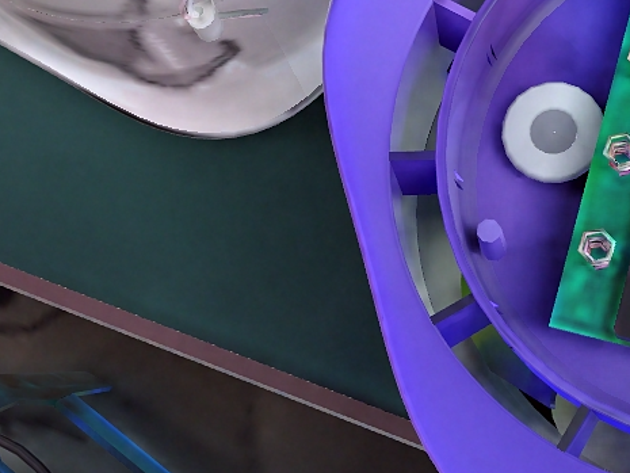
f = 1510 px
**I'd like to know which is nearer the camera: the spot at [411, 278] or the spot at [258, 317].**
spot at [411, 278]

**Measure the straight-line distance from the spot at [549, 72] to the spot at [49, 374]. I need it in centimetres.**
81.4

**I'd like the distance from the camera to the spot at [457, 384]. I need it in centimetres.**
27.2

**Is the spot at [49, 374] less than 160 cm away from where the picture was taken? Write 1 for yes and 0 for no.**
1

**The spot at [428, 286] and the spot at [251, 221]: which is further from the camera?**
spot at [251, 221]

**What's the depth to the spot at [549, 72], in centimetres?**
30.3

